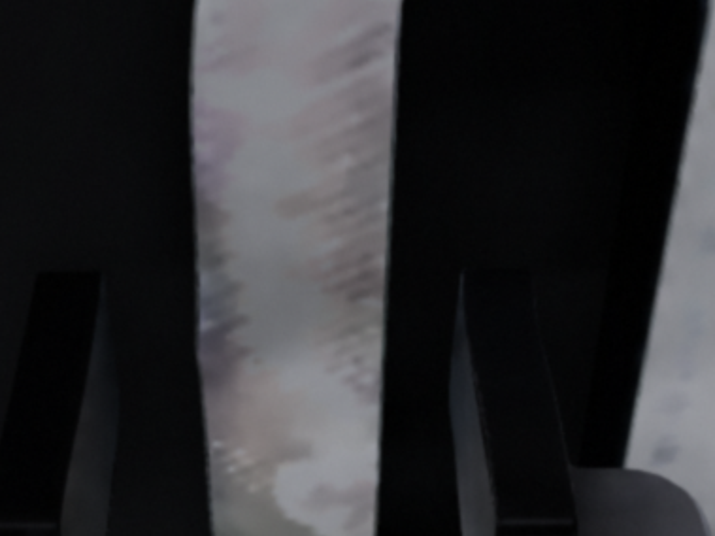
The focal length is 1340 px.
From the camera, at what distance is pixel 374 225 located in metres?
0.136

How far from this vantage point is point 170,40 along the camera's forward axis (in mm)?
146

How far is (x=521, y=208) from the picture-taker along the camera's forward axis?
159 mm

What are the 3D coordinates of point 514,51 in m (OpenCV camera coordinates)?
(0.017, -0.024, 0.147)

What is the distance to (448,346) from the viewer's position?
17.0 centimetres

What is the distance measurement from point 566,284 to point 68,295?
62 mm

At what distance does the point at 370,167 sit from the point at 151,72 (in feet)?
0.102

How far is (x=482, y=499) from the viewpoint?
0.123 metres

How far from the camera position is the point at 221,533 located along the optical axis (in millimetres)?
159

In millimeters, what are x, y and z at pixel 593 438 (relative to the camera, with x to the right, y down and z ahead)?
(30, 22, 171)

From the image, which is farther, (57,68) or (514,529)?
(57,68)

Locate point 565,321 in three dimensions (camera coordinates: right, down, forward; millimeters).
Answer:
(26, 7, 168)

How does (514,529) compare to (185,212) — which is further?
(185,212)

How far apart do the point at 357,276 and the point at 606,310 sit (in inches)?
1.57

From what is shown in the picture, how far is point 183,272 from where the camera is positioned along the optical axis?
163 millimetres

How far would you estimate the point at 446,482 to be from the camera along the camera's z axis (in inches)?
7.21

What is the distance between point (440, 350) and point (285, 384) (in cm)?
3.0

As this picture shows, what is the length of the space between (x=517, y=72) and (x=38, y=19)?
5.3 cm

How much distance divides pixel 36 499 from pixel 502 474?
0.041 meters

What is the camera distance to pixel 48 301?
5.32 inches
